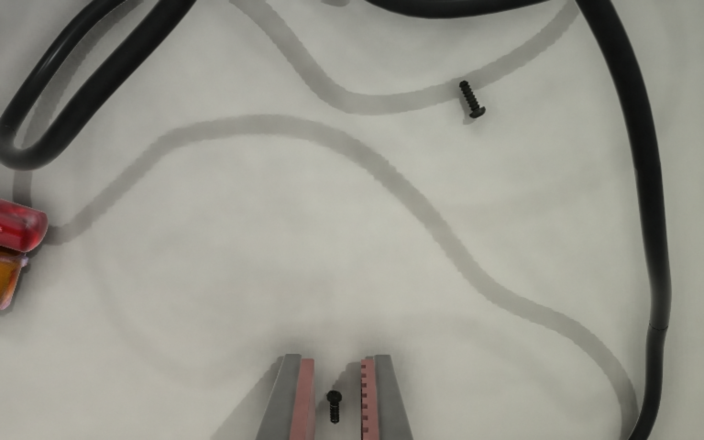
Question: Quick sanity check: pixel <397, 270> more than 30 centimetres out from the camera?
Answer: no

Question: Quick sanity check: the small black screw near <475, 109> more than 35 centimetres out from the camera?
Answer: no

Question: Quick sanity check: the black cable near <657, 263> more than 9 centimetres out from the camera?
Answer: yes

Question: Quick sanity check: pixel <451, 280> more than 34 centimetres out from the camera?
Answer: no

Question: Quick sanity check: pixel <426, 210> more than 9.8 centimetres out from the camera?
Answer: yes

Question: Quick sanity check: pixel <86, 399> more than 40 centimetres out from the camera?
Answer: no

